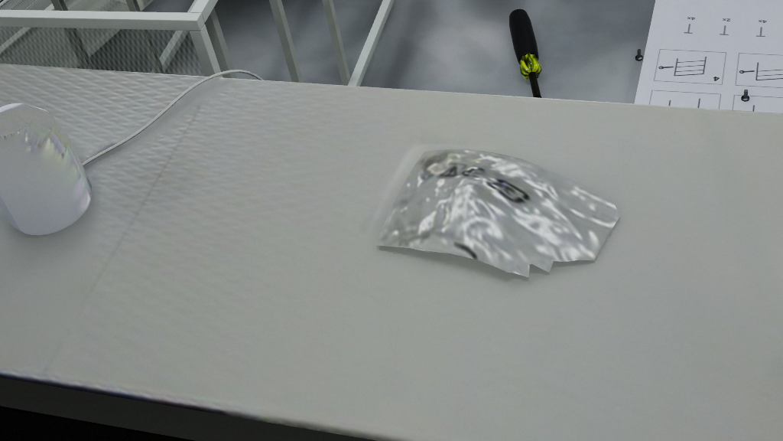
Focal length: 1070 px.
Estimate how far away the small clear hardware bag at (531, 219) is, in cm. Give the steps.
Physical span ≈ 14.4 cm
Opposite edges: (399, 191), (607, 235)
Span in pixels = sqrt((607 - 399)^2 + (235 - 191)^2) = 213 px
Depth = focal length * physical span / span in pixels = 1070 * 14.4 / 213 = 72.3 cm
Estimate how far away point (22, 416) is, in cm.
112.3
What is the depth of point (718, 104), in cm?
121.6
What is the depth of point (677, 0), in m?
1.36
